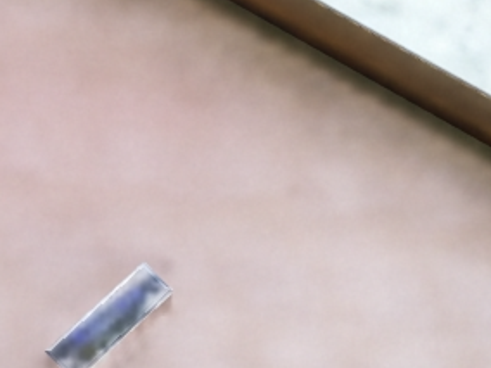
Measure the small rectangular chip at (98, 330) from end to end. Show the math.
Actual size ≈ 2.1 cm
Edges: (59, 367), (157, 276)
Size in pixels = √((157 − 59)² + (367 − 276)²) = 134 px
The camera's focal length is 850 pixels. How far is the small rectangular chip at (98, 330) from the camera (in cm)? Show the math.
Depth = focal length × actual size / size in pixels = 850 × 2.1 / 134 = 13.3 cm
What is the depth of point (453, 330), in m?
0.142
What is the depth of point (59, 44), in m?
0.154
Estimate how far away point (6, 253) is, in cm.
14.0
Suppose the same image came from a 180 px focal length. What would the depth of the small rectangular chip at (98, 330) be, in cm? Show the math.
Depth = focal length × actual size / size in pixels = 180 × 2.1 / 134 = 2.8 cm
